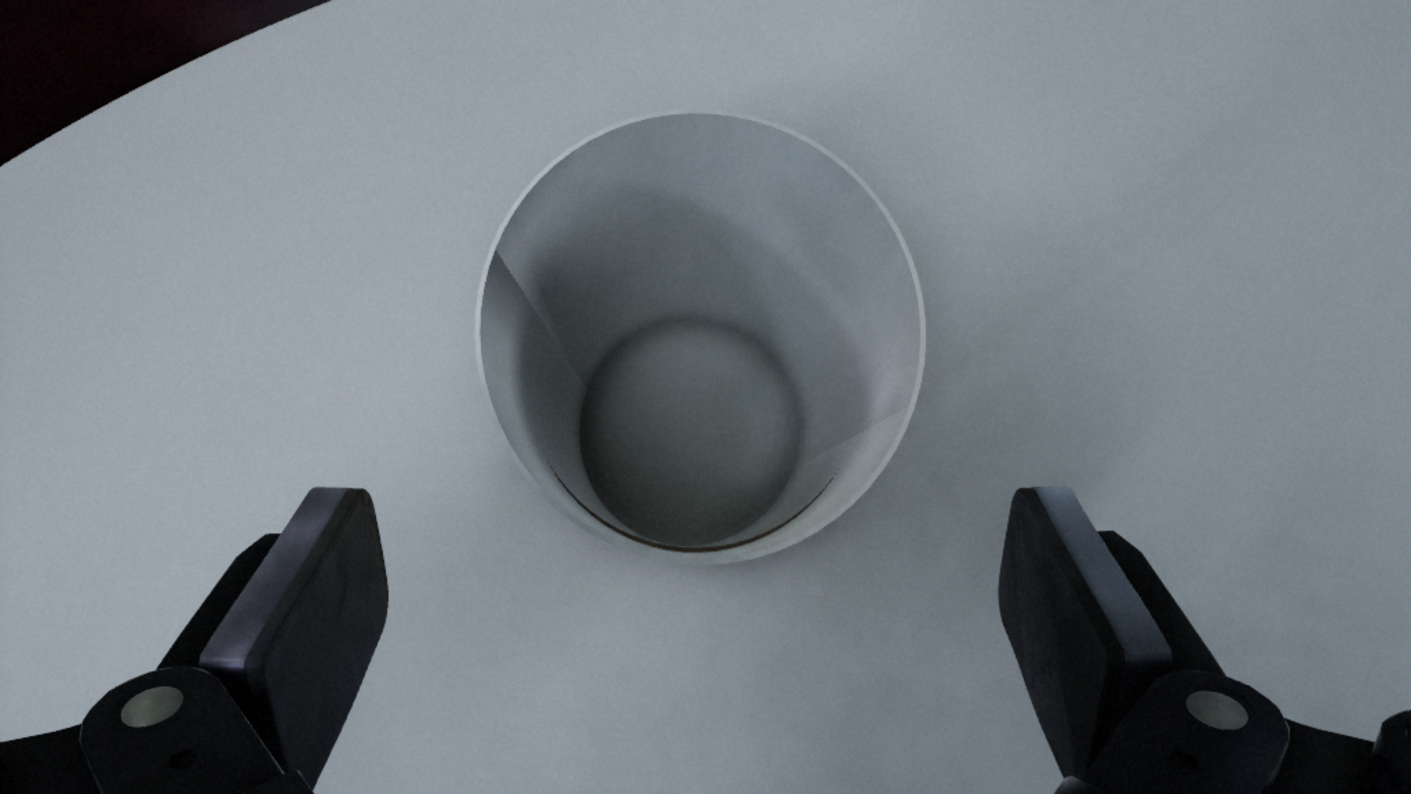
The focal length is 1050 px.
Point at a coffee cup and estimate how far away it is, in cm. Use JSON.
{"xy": [753, 276], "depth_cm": 23.2}
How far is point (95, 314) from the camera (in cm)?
26.8
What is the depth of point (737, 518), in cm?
25.3
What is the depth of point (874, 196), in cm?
17.7
